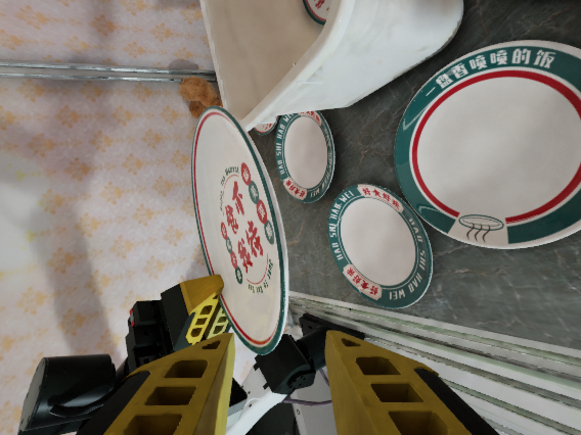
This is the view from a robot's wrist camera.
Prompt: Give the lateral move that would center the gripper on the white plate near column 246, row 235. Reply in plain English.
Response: Roughly 2.5 centimetres left for the white plate near column 246, row 235.

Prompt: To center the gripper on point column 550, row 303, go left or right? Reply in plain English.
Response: Should be right.

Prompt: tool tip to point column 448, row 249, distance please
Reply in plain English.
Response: The gap is 28.5 centimetres.

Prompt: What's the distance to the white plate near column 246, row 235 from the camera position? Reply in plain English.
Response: Somewhere near 20.6 centimetres.

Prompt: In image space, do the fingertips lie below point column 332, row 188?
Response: Yes.

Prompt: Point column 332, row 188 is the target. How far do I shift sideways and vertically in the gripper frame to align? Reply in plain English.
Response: The in-plane displacement from the gripper axis to point column 332, row 188 amounts to 9.8 centimetres right and 4.0 centimetres down.

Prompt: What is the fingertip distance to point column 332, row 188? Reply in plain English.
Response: 37.9 centimetres away.

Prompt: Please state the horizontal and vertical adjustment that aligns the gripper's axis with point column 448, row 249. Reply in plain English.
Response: To line the gripper up with point column 448, row 249 in its own frame, it should move 20.0 centimetres right and 6.5 centimetres down.

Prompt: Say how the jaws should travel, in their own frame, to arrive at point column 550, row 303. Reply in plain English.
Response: The hand-frame displacement from the fingertips to point column 550, row 303 is 24.7 centimetres right, 7.6 centimetres down and 11.4 centimetres forward.

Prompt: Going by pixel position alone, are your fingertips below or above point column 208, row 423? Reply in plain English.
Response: The fingertips appear above point column 208, row 423 in the shot.

